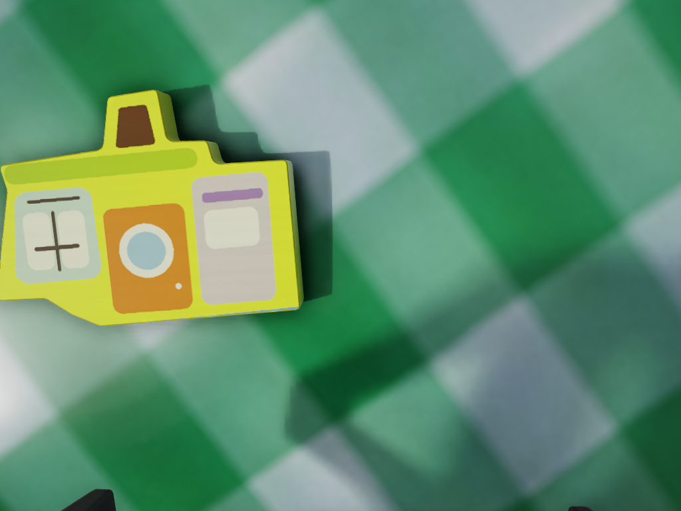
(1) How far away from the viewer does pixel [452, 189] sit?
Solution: 12.7 centimeters
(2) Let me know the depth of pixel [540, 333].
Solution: 12.9 centimeters
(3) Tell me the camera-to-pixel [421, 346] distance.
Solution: 13.0 centimeters
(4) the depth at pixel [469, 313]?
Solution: 12.9 centimeters
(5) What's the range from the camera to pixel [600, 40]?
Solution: 12.2 centimeters
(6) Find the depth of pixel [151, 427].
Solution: 13.6 centimeters
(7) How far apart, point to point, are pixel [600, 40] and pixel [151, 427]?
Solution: 12.9 centimeters
